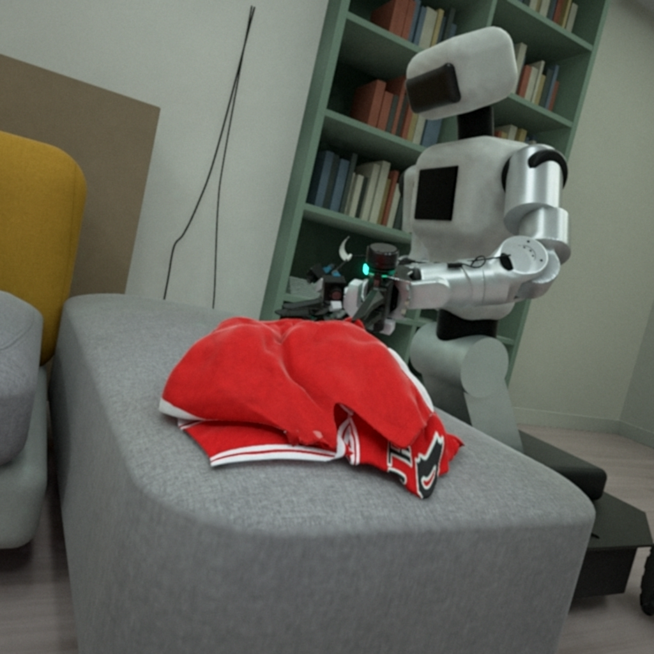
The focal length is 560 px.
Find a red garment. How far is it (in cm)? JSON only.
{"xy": [280, 393], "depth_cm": 52.8}
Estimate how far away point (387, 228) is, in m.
2.13
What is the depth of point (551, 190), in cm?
87.1
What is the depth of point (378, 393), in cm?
56.6
